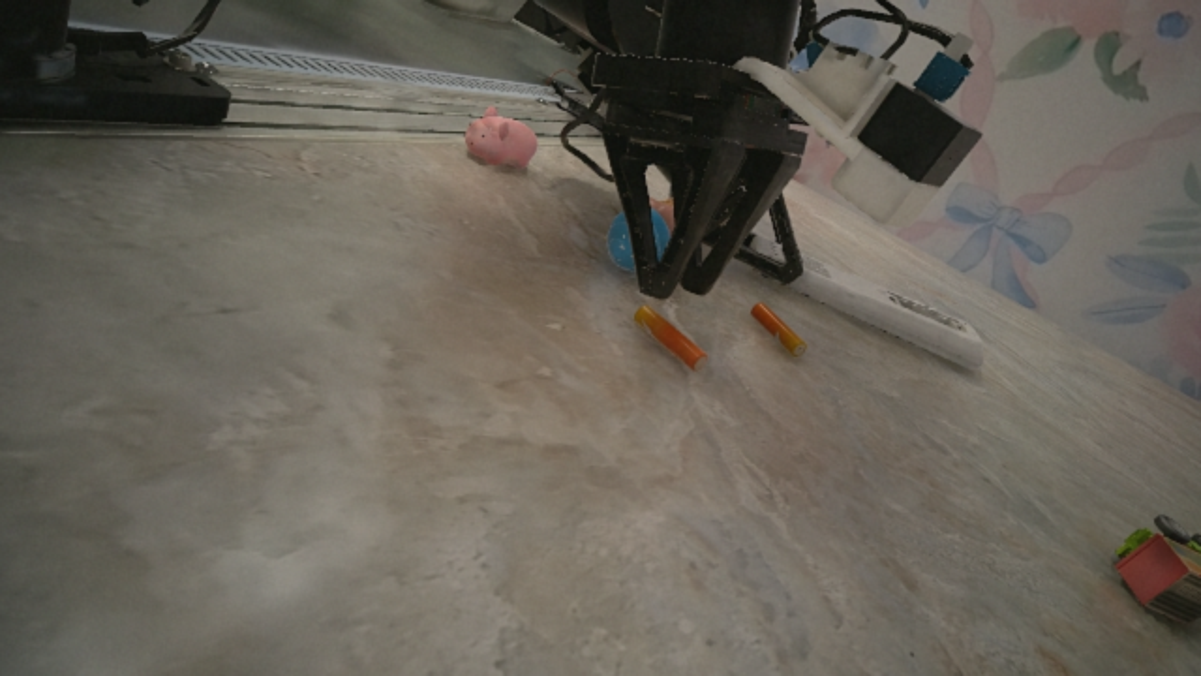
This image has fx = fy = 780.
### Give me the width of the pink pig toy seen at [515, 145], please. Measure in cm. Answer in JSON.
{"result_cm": 4}

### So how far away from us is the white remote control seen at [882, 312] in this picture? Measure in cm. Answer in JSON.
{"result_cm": 55}

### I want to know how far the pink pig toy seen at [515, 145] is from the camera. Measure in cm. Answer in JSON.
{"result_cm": 51}

